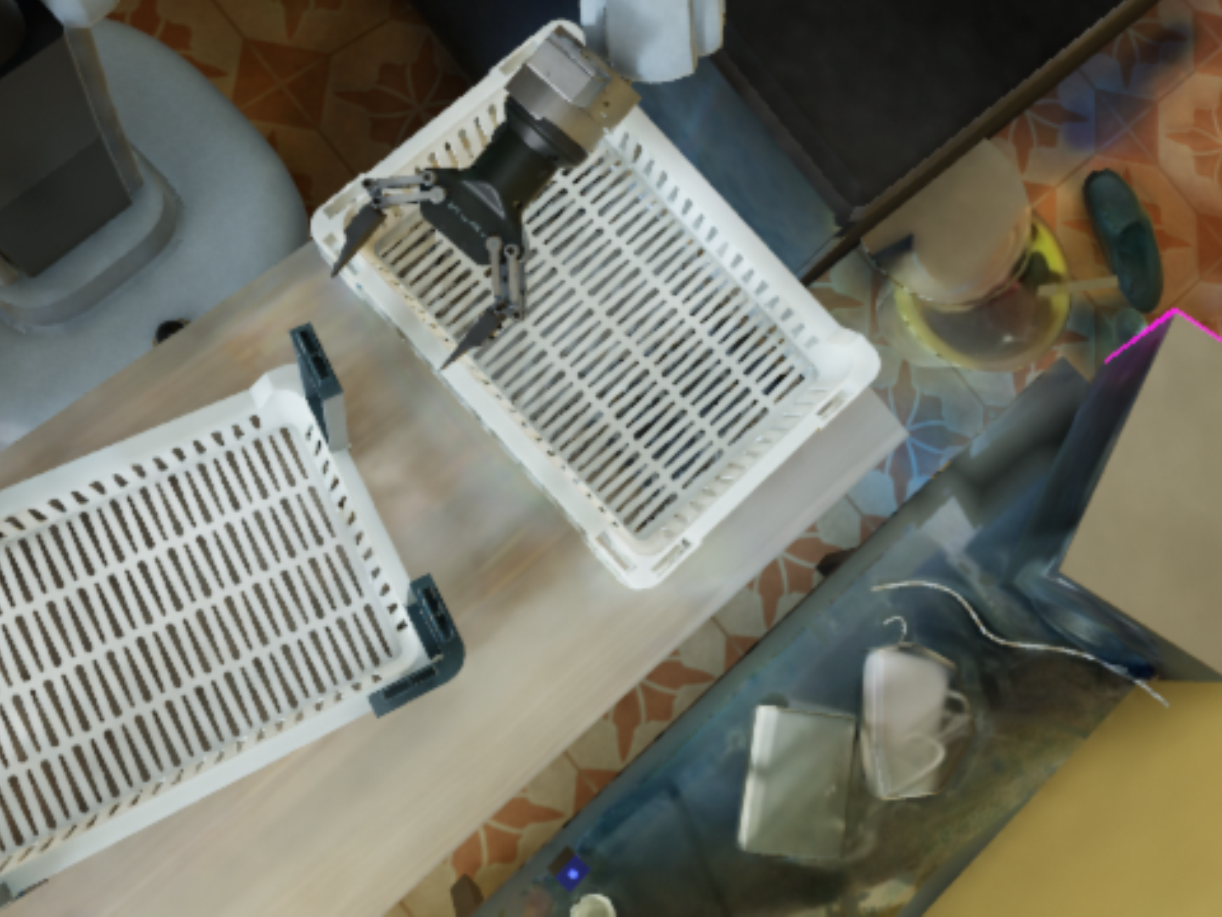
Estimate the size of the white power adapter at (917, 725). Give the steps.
True size ≈ 18.0 cm
Opposite edges: (917, 645), (917, 797)
Size in pixels = 797 - 645 = 152 px
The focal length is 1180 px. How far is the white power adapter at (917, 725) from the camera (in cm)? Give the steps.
Distance from the camera = focal length · true size / size in pixels = 1180 · 18.0 / 152 = 139.7 cm
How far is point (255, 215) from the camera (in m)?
1.57
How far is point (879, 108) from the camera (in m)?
1.33
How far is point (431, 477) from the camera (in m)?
1.08
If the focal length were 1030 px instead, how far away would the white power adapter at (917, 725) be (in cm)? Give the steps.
Distance from the camera = focal length · true size / size in pixels = 1030 · 18.0 / 152 = 122.0 cm
